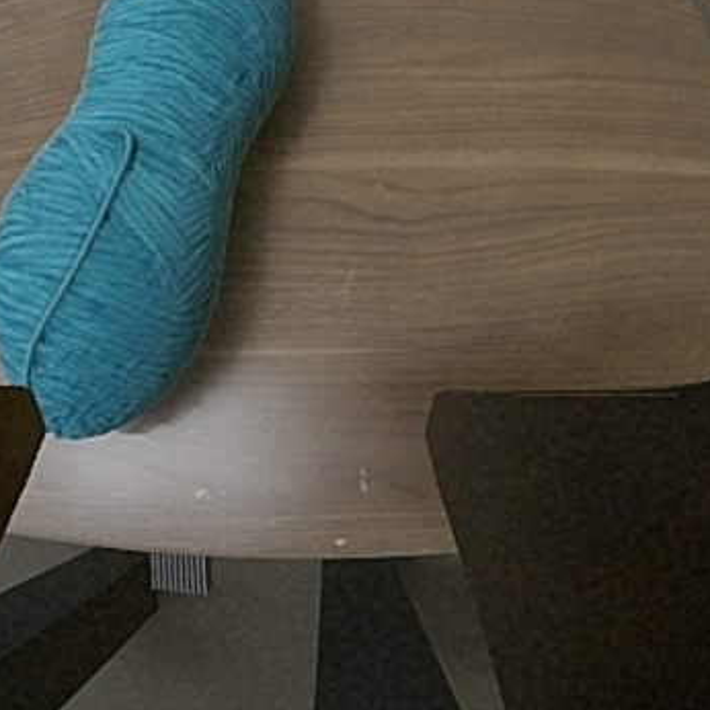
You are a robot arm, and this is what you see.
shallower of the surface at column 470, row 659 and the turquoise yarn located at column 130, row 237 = the turquoise yarn located at column 130, row 237
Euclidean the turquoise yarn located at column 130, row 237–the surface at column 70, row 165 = 4.5 cm
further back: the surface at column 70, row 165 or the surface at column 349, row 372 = the surface at column 349, row 372
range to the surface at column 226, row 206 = 24.6 cm
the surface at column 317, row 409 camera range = 28.5 cm
